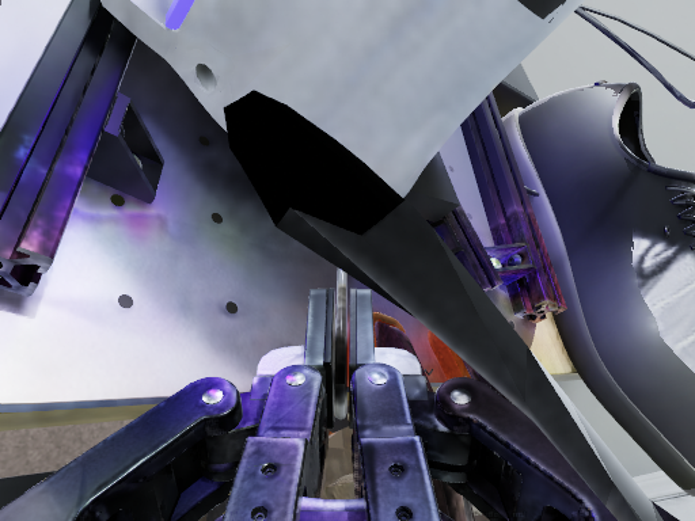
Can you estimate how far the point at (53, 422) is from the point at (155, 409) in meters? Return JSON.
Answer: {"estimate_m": 0.079}
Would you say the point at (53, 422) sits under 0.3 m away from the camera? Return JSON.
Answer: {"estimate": true}
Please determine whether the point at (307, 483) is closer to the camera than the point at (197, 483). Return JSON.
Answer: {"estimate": true}
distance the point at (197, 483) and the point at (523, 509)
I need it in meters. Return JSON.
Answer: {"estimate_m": 0.071}
